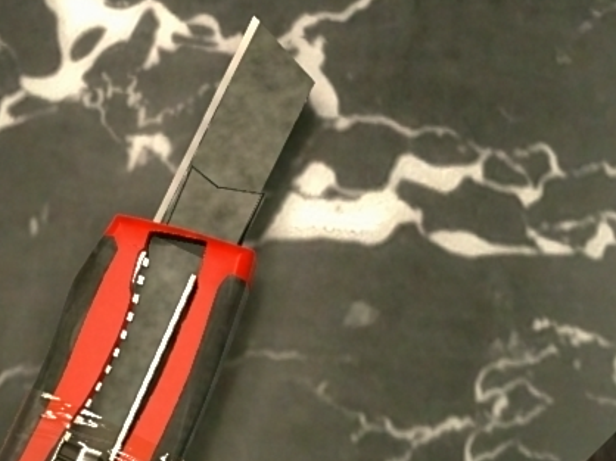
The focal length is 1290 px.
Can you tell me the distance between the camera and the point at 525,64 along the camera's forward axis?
0.28 meters

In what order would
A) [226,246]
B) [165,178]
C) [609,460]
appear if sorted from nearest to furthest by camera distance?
[609,460]
[226,246]
[165,178]

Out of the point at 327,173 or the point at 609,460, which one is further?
the point at 327,173

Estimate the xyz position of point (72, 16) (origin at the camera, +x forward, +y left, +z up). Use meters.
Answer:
(0.284, 0.052, 0.048)

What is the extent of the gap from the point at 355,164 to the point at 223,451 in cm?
6.6

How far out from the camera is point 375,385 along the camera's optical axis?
0.26 meters

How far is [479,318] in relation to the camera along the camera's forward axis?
26.5 cm

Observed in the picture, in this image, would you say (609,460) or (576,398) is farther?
(576,398)

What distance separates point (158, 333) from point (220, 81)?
6.1cm

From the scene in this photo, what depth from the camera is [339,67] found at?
282 millimetres

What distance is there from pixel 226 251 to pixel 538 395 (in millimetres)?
68

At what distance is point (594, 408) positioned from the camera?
26.0cm

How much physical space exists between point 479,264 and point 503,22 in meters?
0.06

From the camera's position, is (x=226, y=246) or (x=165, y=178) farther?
(x=165, y=178)

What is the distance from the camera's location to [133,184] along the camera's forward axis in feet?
0.89

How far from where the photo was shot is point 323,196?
272 millimetres

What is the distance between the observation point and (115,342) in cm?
24.5

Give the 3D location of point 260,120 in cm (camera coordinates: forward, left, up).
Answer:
(26.6, 1.0, 2.3)

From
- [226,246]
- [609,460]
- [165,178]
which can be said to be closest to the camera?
[609,460]

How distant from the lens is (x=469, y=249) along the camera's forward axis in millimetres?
269

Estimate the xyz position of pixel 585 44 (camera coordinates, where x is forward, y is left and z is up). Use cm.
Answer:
(28.4, -6.0, 4.1)

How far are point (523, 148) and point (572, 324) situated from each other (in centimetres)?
3.9
